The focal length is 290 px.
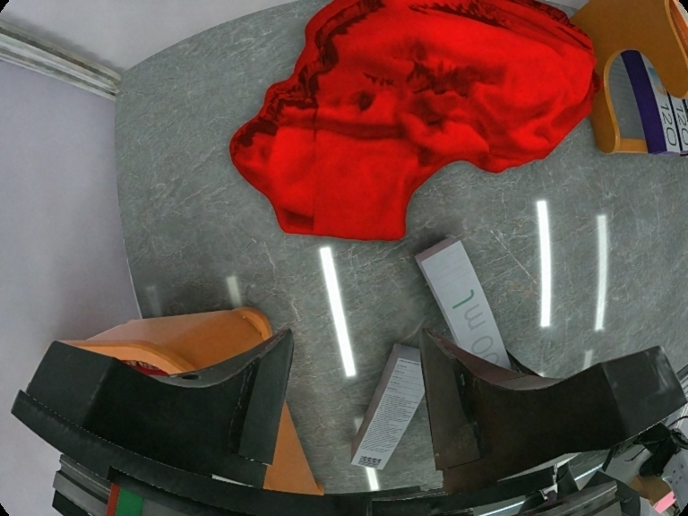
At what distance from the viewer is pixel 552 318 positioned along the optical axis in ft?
0.98

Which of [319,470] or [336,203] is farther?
[319,470]

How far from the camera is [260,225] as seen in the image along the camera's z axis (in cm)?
30.3

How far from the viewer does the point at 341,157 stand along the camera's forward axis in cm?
25.2

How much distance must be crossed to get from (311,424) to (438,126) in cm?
37.4

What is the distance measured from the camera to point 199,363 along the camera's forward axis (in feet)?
0.63

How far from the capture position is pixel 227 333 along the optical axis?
24.8 cm

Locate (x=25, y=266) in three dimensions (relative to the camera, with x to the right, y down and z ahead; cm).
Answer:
(-35.2, 0.9, 18.2)

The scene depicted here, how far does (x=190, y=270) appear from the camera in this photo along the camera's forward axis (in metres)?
0.32

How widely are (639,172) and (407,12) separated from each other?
405mm

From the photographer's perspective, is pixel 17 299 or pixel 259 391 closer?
pixel 259 391

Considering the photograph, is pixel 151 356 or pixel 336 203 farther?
pixel 336 203

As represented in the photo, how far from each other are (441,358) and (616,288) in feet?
1.31

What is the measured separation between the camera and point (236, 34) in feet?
0.88

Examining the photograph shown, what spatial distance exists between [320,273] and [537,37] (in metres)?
0.33

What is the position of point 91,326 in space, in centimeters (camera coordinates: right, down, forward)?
(-33.7, 9.2, 27.9)

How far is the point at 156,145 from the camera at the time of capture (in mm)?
296
